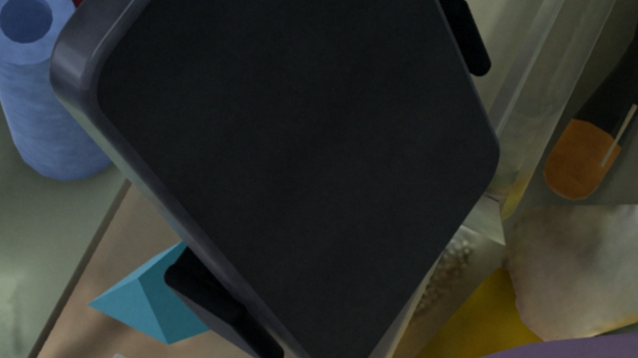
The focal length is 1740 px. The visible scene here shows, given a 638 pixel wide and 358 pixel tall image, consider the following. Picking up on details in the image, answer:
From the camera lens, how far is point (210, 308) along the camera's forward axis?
0.381m

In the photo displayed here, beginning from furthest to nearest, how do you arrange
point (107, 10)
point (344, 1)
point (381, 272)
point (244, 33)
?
point (381, 272)
point (344, 1)
point (244, 33)
point (107, 10)

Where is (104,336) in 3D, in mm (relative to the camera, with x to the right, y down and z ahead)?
(-57, 42, 462)

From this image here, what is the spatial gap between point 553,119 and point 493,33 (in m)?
0.072

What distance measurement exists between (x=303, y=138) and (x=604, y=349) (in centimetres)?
25.0

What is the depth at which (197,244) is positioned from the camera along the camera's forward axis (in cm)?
35.4

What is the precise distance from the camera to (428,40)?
0.389 metres

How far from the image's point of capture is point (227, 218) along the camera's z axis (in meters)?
0.355

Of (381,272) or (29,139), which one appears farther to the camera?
(29,139)

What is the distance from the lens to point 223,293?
1.252 feet

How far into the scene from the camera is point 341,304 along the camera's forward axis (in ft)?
1.365

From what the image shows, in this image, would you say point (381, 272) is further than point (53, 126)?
No

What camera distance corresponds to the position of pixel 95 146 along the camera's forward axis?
2.167 feet

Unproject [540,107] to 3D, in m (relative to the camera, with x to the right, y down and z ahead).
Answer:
(0.069, -0.022, 0.540)

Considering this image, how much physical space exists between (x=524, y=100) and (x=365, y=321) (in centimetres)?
13.4

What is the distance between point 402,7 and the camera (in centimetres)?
37.3

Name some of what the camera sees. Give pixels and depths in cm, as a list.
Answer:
- screwdriver (605, 125): 66.5 cm
- black holder (214, 307): 38.0 cm
